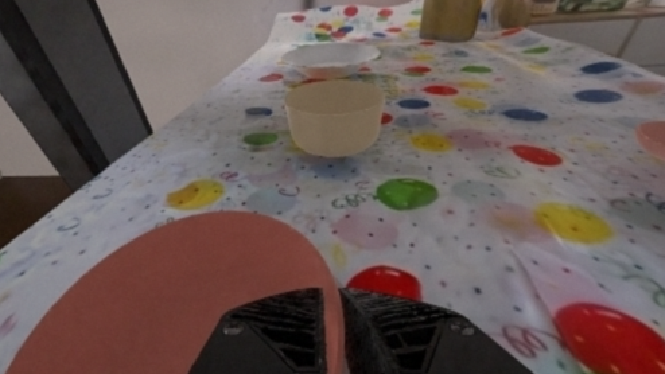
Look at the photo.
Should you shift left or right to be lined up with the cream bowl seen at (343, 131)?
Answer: Right
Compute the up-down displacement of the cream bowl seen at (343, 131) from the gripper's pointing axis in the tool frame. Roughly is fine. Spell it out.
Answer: Ten centimetres up
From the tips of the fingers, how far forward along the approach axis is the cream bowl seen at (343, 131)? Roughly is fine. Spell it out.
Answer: Fourteen centimetres
